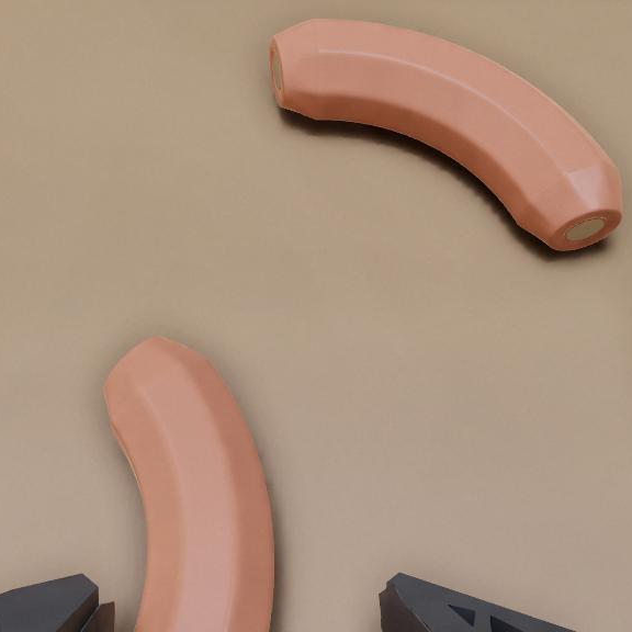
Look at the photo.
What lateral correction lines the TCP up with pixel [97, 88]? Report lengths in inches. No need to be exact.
Left 1 in
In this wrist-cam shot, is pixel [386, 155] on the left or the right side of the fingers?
Right
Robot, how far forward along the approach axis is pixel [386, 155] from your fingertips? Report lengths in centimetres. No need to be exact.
Around 7 cm
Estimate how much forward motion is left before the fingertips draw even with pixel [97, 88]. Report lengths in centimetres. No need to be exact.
Around 8 cm
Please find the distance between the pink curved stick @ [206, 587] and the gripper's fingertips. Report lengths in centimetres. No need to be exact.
Around 1 cm
